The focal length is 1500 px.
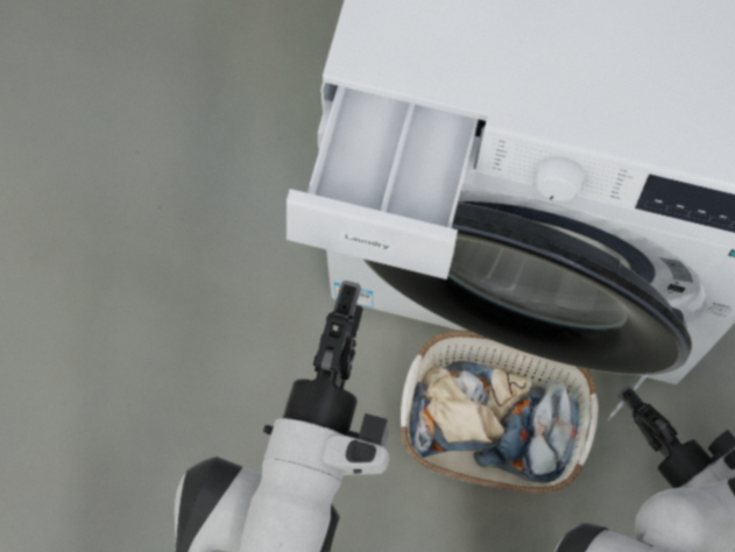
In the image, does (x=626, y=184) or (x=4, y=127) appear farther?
(x=4, y=127)

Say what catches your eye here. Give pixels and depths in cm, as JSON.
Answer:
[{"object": "washer knob", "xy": [556, 182], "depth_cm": 174.1}, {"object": "light blue clothes", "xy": [551, 433], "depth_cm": 242.1}, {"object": "beige clothes", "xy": [453, 391], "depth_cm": 241.3}]

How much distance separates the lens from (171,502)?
97.02 inches

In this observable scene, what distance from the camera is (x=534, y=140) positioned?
5.681 ft

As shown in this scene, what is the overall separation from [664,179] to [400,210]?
0.311m

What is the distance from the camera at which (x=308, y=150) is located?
2638mm

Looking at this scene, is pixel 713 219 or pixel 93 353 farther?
pixel 93 353

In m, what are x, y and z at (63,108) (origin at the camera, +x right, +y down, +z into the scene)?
(-0.539, -0.296, 2.661)

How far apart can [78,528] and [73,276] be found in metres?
0.431

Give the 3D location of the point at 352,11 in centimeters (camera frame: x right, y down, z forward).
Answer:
(-1.8, -31.3, 177.5)

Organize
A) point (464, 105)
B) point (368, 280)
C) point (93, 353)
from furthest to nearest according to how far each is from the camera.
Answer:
point (93, 353) > point (368, 280) > point (464, 105)

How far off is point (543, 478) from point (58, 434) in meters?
0.806

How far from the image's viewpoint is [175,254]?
2.585m

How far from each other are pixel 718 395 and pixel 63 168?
1.192m

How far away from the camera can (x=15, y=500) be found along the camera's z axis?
2466 mm

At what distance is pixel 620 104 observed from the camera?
1741 millimetres

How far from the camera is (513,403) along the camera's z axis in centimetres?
245.0

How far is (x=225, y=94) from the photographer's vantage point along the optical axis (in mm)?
2668
